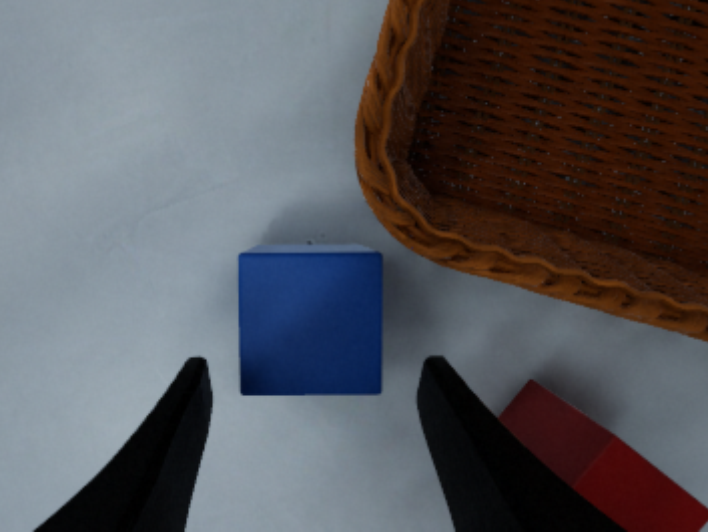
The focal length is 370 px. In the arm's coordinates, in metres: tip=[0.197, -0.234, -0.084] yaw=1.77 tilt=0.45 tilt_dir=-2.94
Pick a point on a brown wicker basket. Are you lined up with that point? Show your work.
Brown wicker basket: pixel (700, 266)
Spot straight below the gripper: (315, 371)
Gap right in the image ~ 0.170 m
Gap up in the image ~ 0.031 m
Image right, in the arm's axes = (cos(yaw), sin(yaw)) = (cos(1.77), sin(1.77)) = (-0.198, 0.980)
Image up, in the arm's axes = (-sin(yaw), cos(yaw)) = (-0.980, -0.198)
Move = gap right * image right + gap up * image up = 0.170 * (-0.198, 0.980) + 0.031 * (-0.980, -0.198) = (-0.064, 0.160) m
New position = tip + move = (0.197, -0.234) + (-0.064, 0.160) = (0.133, -0.074) m
Length of the move = sqrt((-0.064)**2 + 0.160**2) = 0.172 m
Lined up (within 0.02 m)? 0.172 >= 0.02, so no
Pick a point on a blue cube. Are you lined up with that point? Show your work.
Blue cube: pixel (285, 302)
Spot straight below the gripper: (315, 371)
Gap right in the image ~ -0.010 m
Gap up in the image ~ 0.023 m
Image right, in the arm's axes = (cos(yaw), sin(yaw)) = (cos(1.77), sin(1.77)) = (-0.198, 0.980)
Image up, in the arm's axes = (-sin(yaw), cos(yaw)) = (-0.980, -0.198)
Move = gap right * image right + gap up * image up = -0.010 * (-0.198, 0.980) + 0.023 * (-0.980, -0.198) = (-0.021, -0.014) m
New position = tip + move = (0.197, -0.234) + (-0.021, -0.014) = (0.176, -0.248) m
Length of the move = sqrt((-0.021)**2 + (-0.014)**2) = 0.025 m
Lined up (within 0.02 m)? 0.025 >= 0.02, so no
